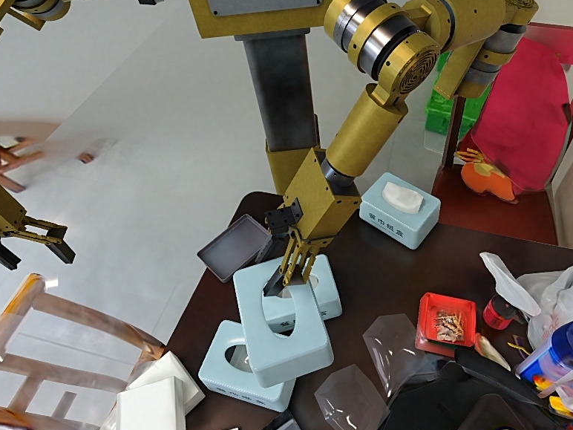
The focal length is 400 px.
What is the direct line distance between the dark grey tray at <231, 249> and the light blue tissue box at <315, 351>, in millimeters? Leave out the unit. 472
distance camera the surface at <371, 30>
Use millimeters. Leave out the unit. 344
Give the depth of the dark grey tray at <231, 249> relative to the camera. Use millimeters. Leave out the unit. 970
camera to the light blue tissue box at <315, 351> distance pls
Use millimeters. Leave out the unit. 540
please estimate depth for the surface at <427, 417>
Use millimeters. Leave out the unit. 706
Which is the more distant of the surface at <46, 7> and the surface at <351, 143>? surface at <46, 7>
